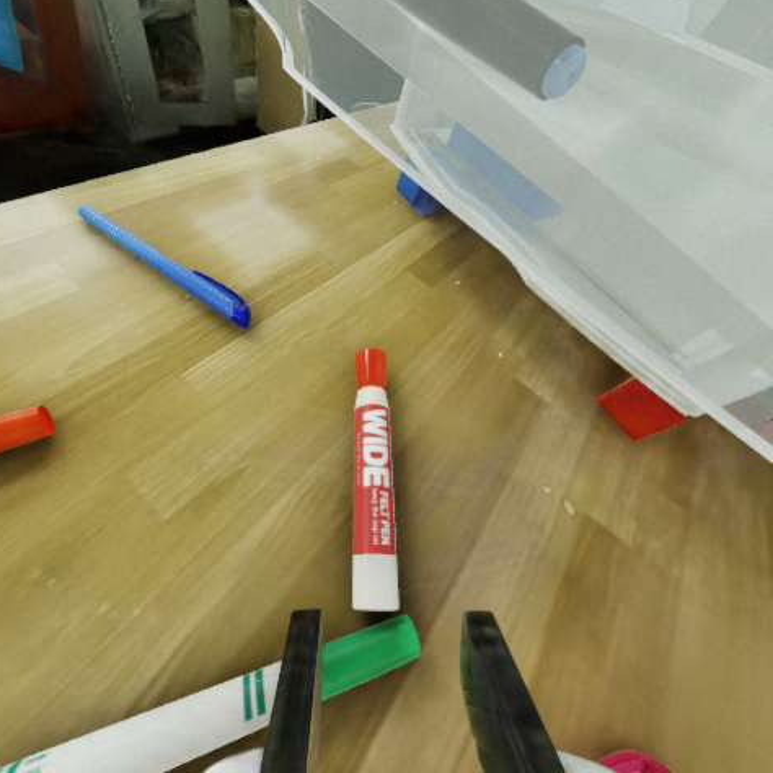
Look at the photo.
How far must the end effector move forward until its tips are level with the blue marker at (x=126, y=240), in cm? 14.0 centimetres
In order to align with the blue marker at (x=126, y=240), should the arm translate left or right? Left
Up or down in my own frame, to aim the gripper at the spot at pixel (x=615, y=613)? Down
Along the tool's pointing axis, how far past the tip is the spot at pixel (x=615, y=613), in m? 0.061 metres
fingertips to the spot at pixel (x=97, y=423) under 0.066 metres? No
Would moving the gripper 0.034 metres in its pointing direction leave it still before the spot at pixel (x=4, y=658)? No
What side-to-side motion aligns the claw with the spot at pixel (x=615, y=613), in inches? Right: 4.4 inches
